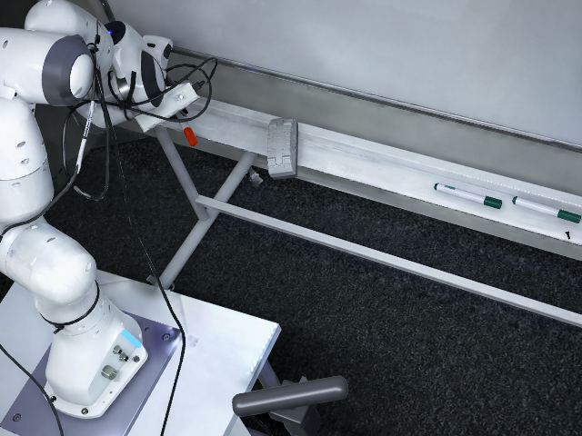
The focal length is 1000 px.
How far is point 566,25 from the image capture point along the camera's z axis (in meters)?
1.58

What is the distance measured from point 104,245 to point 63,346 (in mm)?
1235

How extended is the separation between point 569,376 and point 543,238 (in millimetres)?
382

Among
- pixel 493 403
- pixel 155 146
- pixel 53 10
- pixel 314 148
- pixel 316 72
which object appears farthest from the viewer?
pixel 155 146

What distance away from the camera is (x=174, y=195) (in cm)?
310.7

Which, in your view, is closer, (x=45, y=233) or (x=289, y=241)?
(x=45, y=233)

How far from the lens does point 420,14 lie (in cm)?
171.9

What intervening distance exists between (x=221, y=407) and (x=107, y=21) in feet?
3.06

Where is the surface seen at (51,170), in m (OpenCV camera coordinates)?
(-0.755, -0.150, 3.158)

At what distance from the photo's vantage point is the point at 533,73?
1.70m

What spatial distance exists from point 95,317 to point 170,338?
18.9 centimetres

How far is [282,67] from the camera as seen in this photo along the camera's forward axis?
2.04 meters

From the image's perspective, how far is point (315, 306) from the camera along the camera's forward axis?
276.6 centimetres

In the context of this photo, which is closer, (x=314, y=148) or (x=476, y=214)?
(x=476, y=214)

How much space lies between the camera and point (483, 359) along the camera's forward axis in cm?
256.5

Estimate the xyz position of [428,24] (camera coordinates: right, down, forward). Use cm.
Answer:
(23.8, -33.3, 172.8)

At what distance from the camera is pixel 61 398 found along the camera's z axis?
1890 mm
